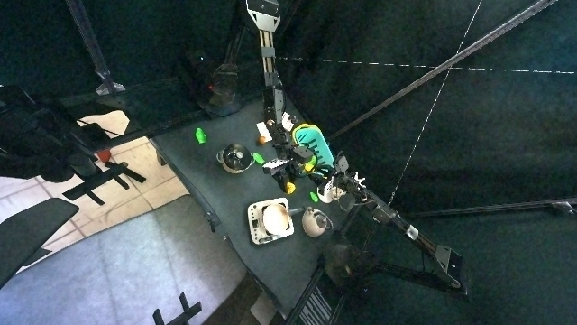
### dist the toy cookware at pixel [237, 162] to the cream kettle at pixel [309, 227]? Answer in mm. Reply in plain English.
The direct distance between the toy cookware at pixel [237, 162] and the cream kettle at pixel [309, 227] works out to 426 mm.

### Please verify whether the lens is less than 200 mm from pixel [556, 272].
Nope

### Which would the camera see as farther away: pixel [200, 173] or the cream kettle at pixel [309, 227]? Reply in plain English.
Seen from the camera, of pixel [200, 173] and the cream kettle at pixel [309, 227] the further one is the cream kettle at pixel [309, 227].

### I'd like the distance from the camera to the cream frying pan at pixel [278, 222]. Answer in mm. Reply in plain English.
The cream frying pan at pixel [278, 222] is at a depth of 712 mm.

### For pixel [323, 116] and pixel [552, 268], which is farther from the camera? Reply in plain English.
Checking pixel [323, 116] against pixel [552, 268], the farther from the camera turns out to be pixel [323, 116].

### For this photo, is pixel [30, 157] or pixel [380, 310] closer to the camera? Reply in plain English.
Between pixel [30, 157] and pixel [380, 310], the one that comes first in depth is pixel [30, 157].

